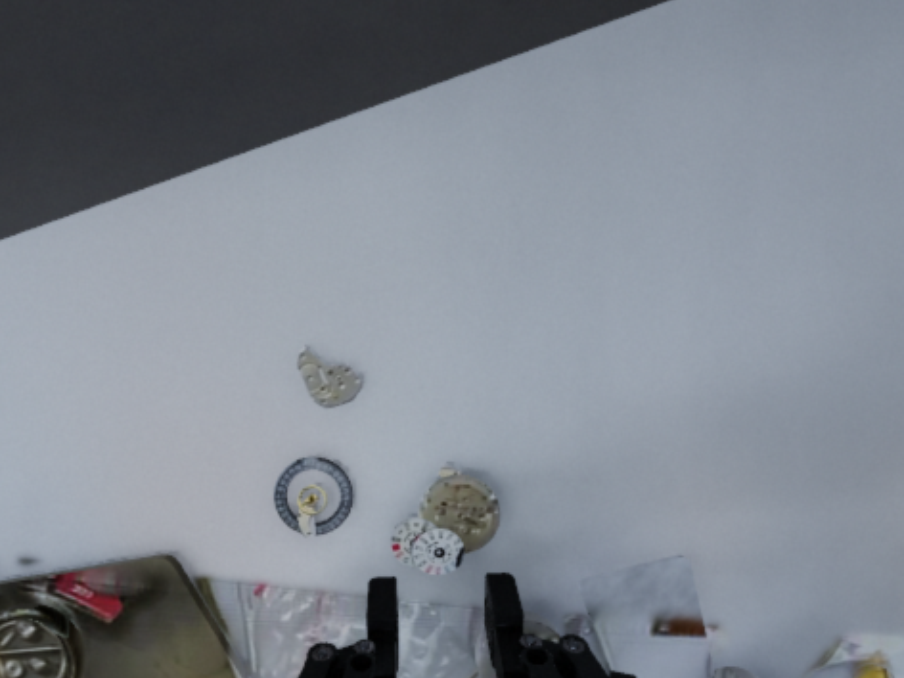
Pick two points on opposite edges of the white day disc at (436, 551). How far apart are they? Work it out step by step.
Physical size ≈ 1.8 cm
Endpoints: (410, 551), (464, 551)
Apparent size = 464 - 410 = 54 px
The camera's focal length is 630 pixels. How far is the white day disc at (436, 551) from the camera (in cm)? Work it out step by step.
Distance from the camera = focal length × physical size / apparent size = 630 × 1.8 / 54 = 21.0 cm
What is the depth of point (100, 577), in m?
0.205
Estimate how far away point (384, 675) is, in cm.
15.0
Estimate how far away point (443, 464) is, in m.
0.204
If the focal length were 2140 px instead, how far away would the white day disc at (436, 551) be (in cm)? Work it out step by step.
Distance from the camera = focal length × physical size / apparent size = 2140 × 1.8 / 54 = 71.3 cm
